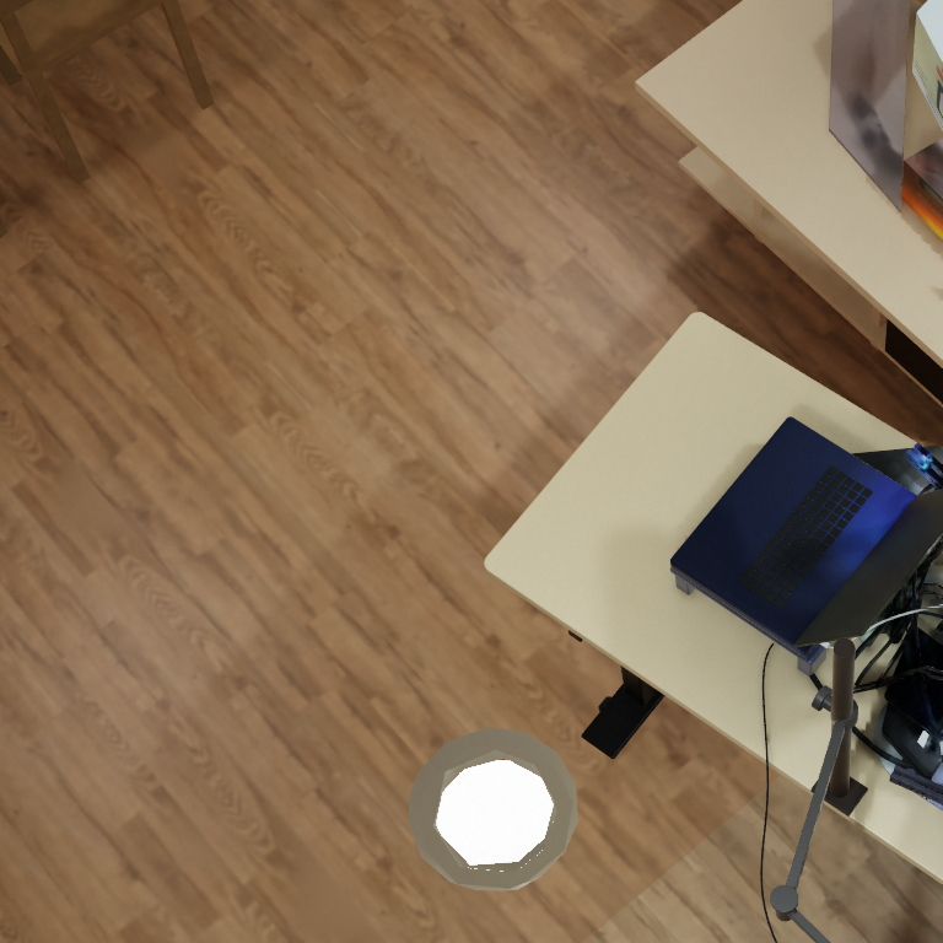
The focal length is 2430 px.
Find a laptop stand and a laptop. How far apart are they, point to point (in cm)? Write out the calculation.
Laptop stand: at (804, 666), depth ≈ 429.9 cm
Laptop: at (819, 581), depth ≈ 429.8 cm
Offset across the image ≈ 15.2 cm
Depth offset = 429.9 - 429.8 = 0.1 cm
Total distance = √(offset across the image² + depth offset²) = √(15.2² + 0.1²) = 15.2 cm
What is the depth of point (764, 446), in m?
4.434
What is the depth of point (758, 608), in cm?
428.9
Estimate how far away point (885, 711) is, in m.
4.254
